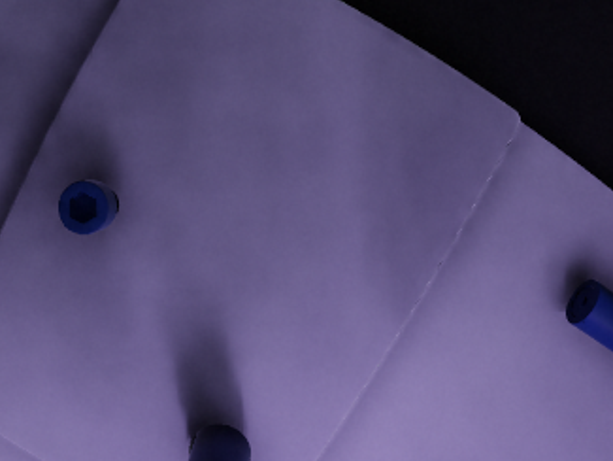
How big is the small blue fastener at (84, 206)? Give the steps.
Actual size ≈ 1.4 cm
Edges: (58, 206), (118, 206)
Apparent size = 118 - 58 = 60 px
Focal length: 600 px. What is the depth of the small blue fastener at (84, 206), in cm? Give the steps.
Depth = focal length * actual size / apparent size = 600 * 1.4 / 60 = 14.0 cm
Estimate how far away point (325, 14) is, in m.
0.138
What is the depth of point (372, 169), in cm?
14.5
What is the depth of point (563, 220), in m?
0.159
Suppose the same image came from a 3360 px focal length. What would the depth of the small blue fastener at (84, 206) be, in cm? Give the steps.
Depth = focal length * actual size / apparent size = 3360 * 1.4 / 60 = 78.4 cm
